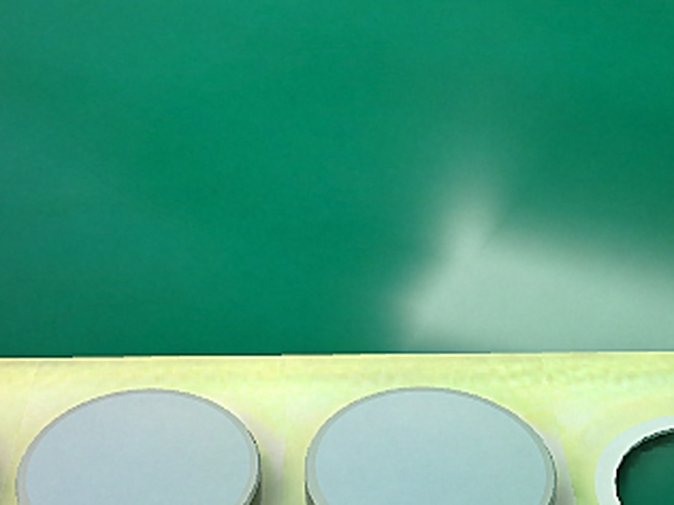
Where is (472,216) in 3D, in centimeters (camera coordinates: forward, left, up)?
(20.2, -2.0, 0.5)

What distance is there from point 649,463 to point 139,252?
7.7cm

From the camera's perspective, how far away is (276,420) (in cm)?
16.2

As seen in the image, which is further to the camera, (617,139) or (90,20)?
(90,20)

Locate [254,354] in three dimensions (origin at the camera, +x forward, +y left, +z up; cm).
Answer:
(17.5, 1.1, -1.3)

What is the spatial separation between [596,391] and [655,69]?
0.303ft

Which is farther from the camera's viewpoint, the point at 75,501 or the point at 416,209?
the point at 416,209

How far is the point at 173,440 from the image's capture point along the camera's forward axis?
15.2 cm

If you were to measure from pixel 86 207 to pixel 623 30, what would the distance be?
0.358 ft

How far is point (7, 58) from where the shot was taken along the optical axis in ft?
0.81

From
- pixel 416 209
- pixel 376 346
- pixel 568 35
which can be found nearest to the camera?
pixel 376 346

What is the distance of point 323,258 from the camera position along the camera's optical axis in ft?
0.63

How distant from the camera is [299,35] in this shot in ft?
0.84

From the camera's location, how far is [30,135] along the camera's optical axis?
0.22m

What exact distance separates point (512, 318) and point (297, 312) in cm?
2.8

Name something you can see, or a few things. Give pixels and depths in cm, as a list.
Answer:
- grey disc (122, 476): 14.7 cm

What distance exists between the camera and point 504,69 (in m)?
0.24

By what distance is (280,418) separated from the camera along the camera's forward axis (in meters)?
0.16
